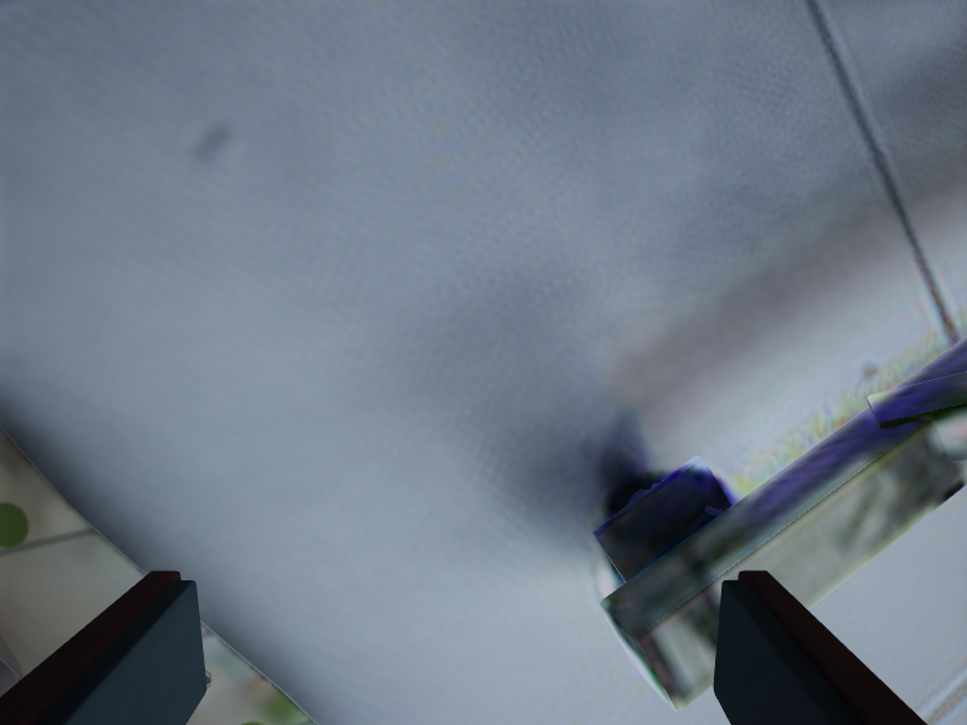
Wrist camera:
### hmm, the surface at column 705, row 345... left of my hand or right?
right

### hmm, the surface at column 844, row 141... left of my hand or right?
right

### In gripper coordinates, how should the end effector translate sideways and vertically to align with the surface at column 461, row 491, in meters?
0.004 to the left / 0.022 down

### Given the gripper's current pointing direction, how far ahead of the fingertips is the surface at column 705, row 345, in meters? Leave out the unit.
0.121

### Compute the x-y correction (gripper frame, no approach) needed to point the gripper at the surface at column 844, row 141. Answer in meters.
0.150 to the right / 0.104 up

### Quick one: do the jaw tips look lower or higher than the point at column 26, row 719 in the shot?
higher

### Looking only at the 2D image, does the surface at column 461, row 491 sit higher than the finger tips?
yes

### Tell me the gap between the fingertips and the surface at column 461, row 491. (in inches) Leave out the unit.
3.6

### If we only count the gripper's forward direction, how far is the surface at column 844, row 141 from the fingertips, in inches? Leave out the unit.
5.8

